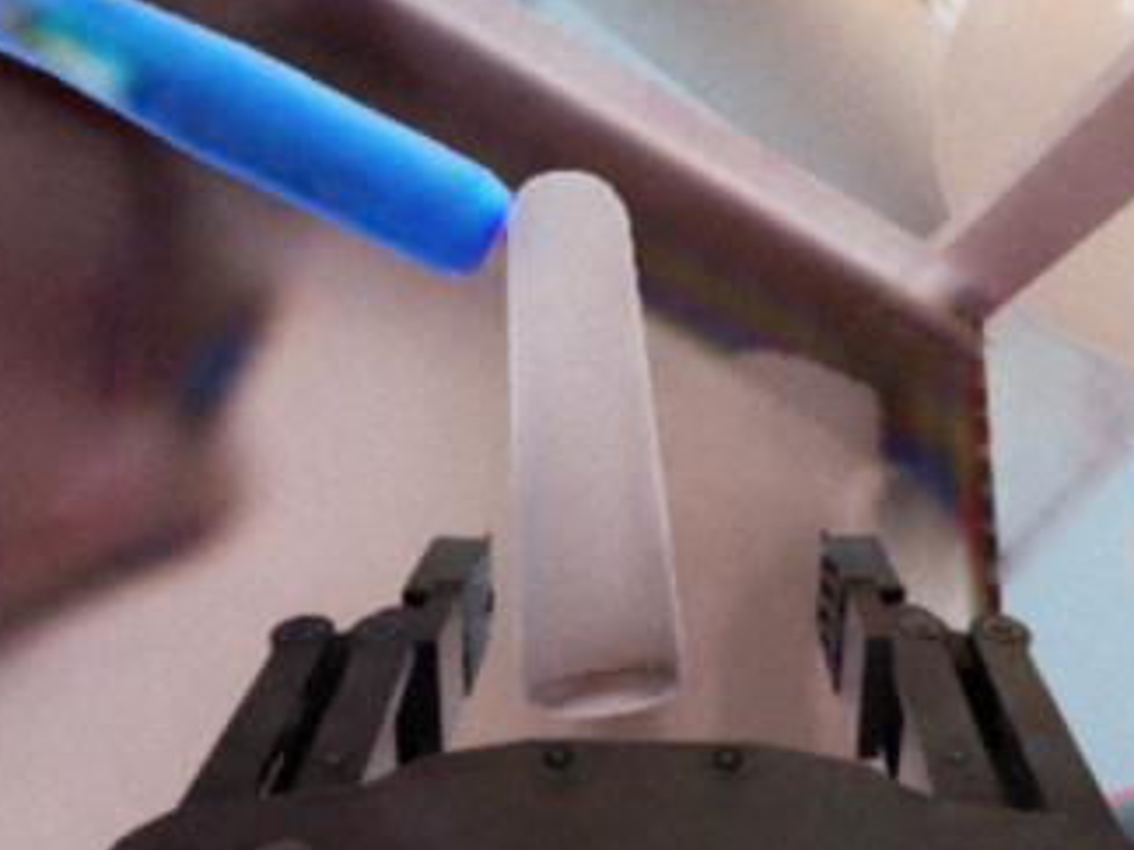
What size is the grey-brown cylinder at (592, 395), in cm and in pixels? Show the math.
Actual span ≈ 13.2 cm
Endpoints: (588, 175), (599, 716)
Span in pixels = √((599 - 588)² + (716 - 175)²) = 541 px
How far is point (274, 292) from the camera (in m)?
0.219
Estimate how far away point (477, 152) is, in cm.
28.1
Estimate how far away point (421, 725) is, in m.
0.116
